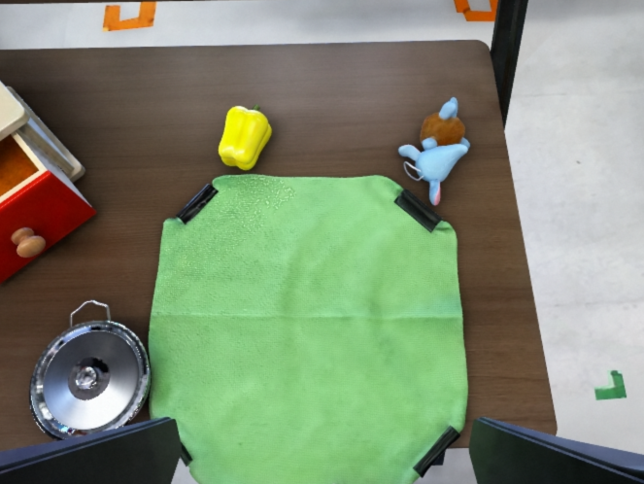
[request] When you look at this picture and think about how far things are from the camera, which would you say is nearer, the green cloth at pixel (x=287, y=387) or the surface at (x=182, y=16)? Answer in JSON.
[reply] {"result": "green cloth at pixel (x=287, y=387)"}
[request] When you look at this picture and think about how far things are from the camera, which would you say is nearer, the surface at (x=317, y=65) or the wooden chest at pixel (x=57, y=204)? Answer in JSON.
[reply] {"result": "wooden chest at pixel (x=57, y=204)"}
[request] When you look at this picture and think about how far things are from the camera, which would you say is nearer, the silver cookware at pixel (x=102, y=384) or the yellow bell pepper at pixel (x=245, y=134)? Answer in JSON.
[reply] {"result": "silver cookware"}
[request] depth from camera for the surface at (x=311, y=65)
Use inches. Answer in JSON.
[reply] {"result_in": 22.8}
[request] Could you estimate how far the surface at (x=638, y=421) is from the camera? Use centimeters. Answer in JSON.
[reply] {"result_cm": 108.1}
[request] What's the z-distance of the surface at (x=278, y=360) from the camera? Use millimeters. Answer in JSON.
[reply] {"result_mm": 456}
